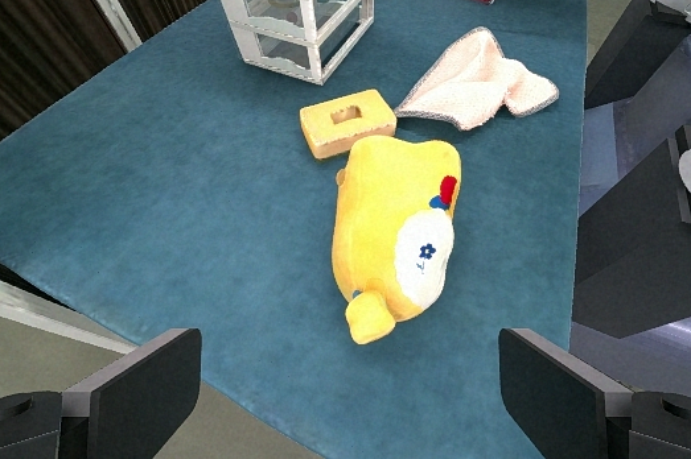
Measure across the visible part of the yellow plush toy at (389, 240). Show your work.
Real span ≈ 9.7 cm
Endpoints: (332, 235), (451, 247)
Span in the image = √((451 - 332)² + (247 - 235)²) = 120 px
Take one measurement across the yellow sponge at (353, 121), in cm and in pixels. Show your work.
Real span ≈ 11.4 cm
Endpoints: (304, 138), (390, 109)
Span in the image = √((390 - 304)² + (138 - 109)²) = 91 px
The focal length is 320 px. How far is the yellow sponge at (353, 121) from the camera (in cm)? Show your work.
Depth = focal length × real span / span in the image = 320 × 11.4 / 91 = 40.1 cm
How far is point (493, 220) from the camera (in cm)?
35.0
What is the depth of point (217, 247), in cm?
33.2
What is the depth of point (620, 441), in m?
0.05
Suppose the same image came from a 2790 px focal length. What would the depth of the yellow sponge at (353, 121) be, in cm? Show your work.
Depth = focal length × real span / span in the image = 2790 × 11.4 / 91 = 349.5 cm
